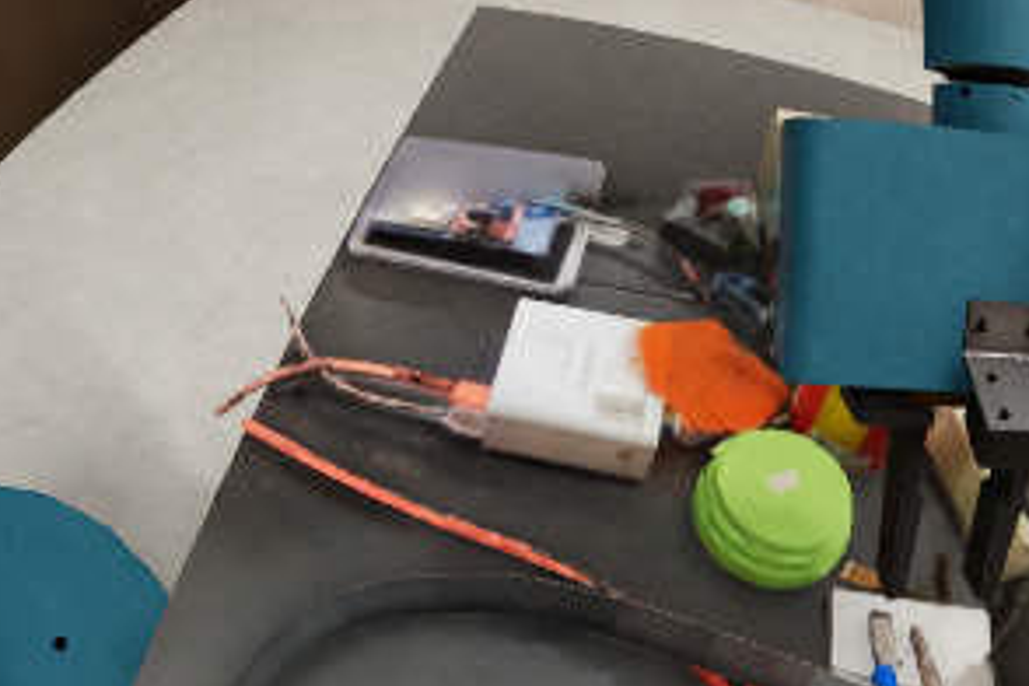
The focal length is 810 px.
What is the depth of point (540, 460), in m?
0.413
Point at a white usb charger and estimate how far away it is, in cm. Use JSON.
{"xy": [540, 386], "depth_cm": 40.7}
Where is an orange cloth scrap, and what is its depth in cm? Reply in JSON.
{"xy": [733, 390], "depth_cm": 40.9}
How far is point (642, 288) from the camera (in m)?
0.506
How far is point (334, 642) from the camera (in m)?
0.341
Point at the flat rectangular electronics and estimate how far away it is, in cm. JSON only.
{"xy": [421, 194], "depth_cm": 52.9}
